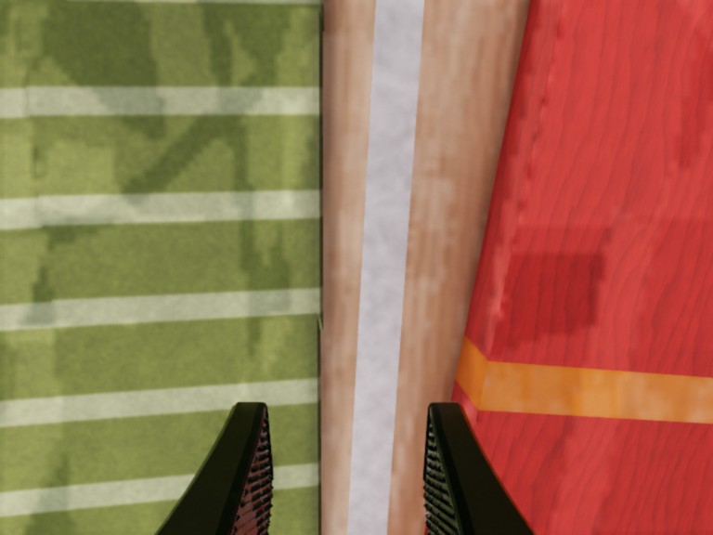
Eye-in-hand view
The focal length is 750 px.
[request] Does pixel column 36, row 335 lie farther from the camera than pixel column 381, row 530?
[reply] No
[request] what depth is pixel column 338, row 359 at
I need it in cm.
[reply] About 21 centimetres
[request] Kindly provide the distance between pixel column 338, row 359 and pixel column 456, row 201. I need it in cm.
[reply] About 5 centimetres
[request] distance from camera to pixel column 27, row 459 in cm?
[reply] About 19 centimetres
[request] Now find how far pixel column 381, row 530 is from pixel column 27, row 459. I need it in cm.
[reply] About 10 centimetres
